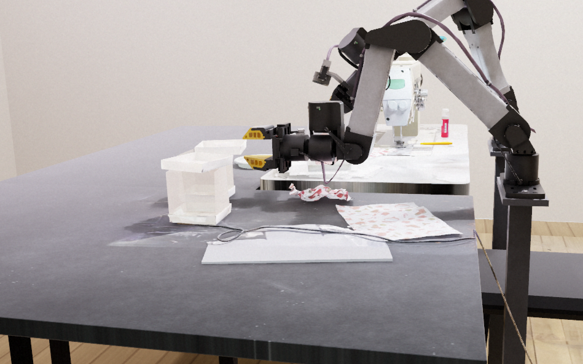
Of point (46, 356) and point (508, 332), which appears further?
point (46, 356)

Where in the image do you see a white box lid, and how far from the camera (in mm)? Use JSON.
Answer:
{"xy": [179, 162], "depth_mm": 1218}

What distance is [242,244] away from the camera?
1.094m

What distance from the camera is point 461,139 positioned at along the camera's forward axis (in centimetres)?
204.2

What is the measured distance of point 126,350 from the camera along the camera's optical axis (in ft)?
7.408

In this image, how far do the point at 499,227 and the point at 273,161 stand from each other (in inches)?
31.08

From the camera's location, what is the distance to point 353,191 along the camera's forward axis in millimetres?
1475

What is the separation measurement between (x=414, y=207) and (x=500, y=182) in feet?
0.647

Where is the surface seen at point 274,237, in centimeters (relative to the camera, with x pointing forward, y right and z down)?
(113.0, -2.9, 9.6)

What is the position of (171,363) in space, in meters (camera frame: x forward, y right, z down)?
(2.157, -0.398, 0.601)

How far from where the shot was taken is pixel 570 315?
4.540ft

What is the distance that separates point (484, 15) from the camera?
1651mm

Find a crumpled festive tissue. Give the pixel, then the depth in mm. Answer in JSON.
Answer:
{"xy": [318, 191], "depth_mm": 1366}

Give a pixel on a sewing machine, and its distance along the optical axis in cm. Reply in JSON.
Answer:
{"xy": [403, 83], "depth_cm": 180.6}

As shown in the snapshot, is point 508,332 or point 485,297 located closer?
point 508,332

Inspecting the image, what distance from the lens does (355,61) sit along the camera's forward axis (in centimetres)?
157.2

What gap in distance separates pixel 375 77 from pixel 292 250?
43.9 cm

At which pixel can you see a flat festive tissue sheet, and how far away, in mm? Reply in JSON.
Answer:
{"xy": [402, 225], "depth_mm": 1182}

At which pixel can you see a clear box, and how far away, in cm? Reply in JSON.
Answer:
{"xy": [211, 183], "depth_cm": 120.9}

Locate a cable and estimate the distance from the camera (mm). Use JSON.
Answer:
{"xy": [240, 231], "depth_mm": 1163}

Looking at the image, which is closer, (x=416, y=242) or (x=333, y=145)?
(x=416, y=242)

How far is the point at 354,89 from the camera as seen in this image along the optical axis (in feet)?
4.389

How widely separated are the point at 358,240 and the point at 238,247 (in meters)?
0.200
